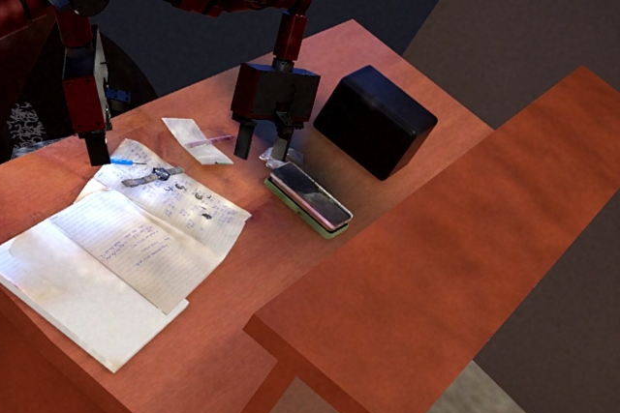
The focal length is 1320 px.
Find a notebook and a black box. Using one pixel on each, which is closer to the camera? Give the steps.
Notebook: at (32, 264), depth ≈ 189.6 cm
Black box: at (366, 129), depth ≈ 260.8 cm
Depths: 189.6 < 260.8
Closer to the camera: notebook
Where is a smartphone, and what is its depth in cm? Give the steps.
Pixel: (333, 217)
Edges: (278, 166), (343, 223)
Size in pixels = √((343 − 278)² + (223 − 166)²) = 86 px
Actual size ≈ 16.1 cm
Depth = focal length × actual size ÷ size in pixels = 1320 × 16.1 ÷ 86 = 247.1 cm
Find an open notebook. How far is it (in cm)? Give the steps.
Pixel: (117, 224)
Edges: (95, 175), (214, 269)
Size in pixels = √((214 − 95)² + (269 − 175)²) = 152 px
Actual size ≈ 25.1 cm
Depth = focal length × actual size ÷ size in pixels = 1320 × 25.1 ÷ 152 = 218.0 cm
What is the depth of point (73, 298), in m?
1.886
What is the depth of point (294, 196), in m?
2.387
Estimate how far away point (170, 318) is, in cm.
196.1
